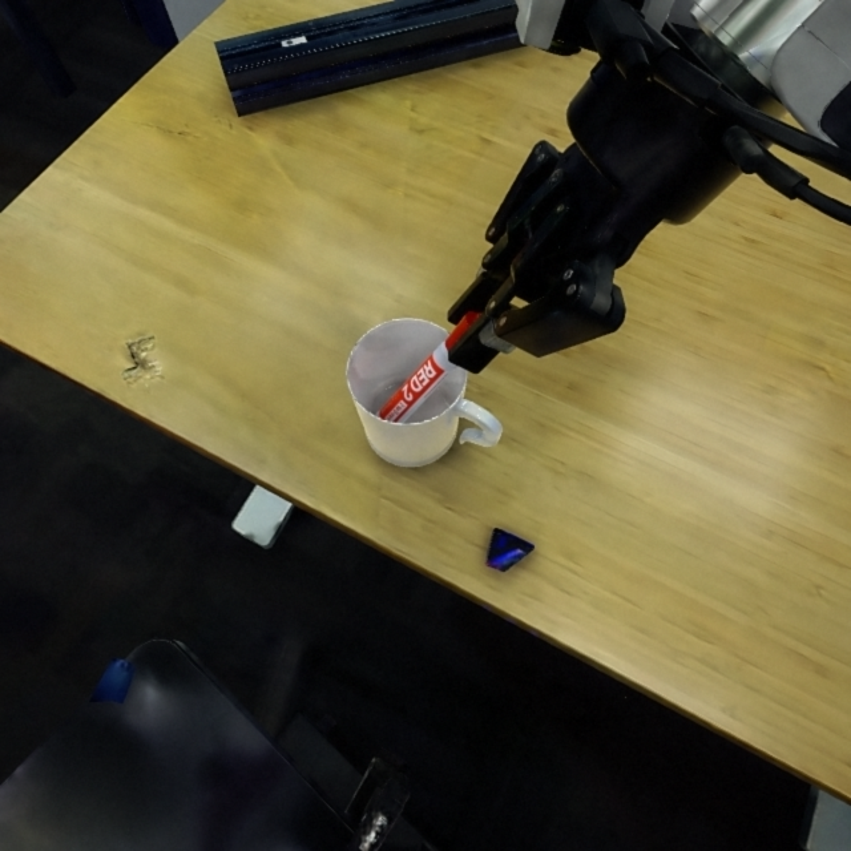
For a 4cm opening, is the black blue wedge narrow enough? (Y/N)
Y
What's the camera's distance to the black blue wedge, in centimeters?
38.7
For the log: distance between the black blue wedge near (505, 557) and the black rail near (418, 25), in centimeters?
47.5
